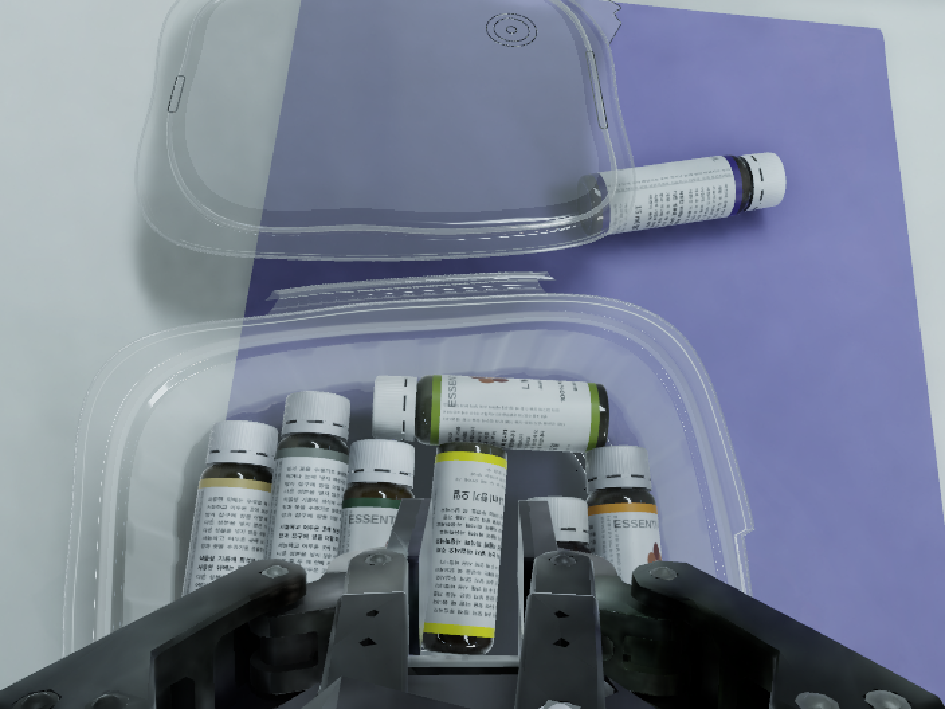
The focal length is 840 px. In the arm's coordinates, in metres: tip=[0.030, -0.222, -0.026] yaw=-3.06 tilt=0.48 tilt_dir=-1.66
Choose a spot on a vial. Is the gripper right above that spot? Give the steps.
Vial: at (509, 411)
Going straight down, the gripper lands at: (463, 556)
Error right in the picture ≈ 0.015 m
Error up in the picture ≈ 0.046 m
Picture right, in the arm's axes = (cos(yaw), sin(yaw)) = (cos(-3.06), sin(-3.06)) = (-0.997, -0.082)
Picture up, in the arm's axes = (-sin(yaw), cos(yaw)) = (0.082, -0.997)
Move = error right * picture right + error up * picture up = 0.015 * (-0.997, -0.082) + 0.046 * (0.082, -0.997) = (-0.011, -0.047) m
New position = tip + move = (0.030, -0.222) + (-0.011, -0.047) = (0.019, -0.269) m
Length of the move = sqrt((-0.011)^2 + (-0.047)^2) = 0.048 m
Lined up (within 0.02 m)? 0.048 >= 0.02, so no
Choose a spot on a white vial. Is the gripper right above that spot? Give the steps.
White vial: at (694, 202)
Going straight down, the gripper lands at: (463, 556)
Error right in the picture ≈ 0.086 m
Error up in the picture ≈ 0.129 m
Picture right, in the arm's axes = (cos(yaw), sin(yaw)) = (cos(-3.06), sin(-3.06)) = (-0.997, -0.082)
Picture up, in the arm's axes = (-sin(yaw), cos(yaw)) = (0.082, -0.997)
Move = error right * picture right + error up * picture up = 0.086 * (-0.997, -0.082) + 0.129 * (0.082, -0.997) = (-0.075, -0.136) m
New position = tip + move = (0.030, -0.222) + (-0.075, -0.136) = (-0.045, -0.358) m
Length of the move = sqrt((-0.075)^2 + (-0.136)^2) = 0.155 m
Lined up (within 0.02 m)? 0.155 >= 0.02, so no
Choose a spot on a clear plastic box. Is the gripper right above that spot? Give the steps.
Clear plastic box: at (349, 151)
Going straight down, the gripper lands at: (463, 556)
Error right in the picture ≈ -0.041 m
Error up in the picture ≈ 0.136 m
Picture right, in the arm's axes = (cos(yaw), sin(yaw)) = (cos(-3.06), sin(-3.06)) = (-0.997, -0.082)
Picture up, in the arm's axes = (-sin(yaw), cos(yaw)) = (0.082, -0.997)
Move = error right * picture right + error up * picture up = -0.041 * (-0.997, -0.082) + 0.136 * (0.082, -0.997) = (0.052, -0.132) m
New position = tip + move = (0.030, -0.222) + (0.052, -0.132) = (0.082, -0.354) m
Length of the move = sqrt(0.052^2 + (-0.132)^2) = 0.142 m
Lined up (within 0.02 m)? 0.142 >= 0.02, so no
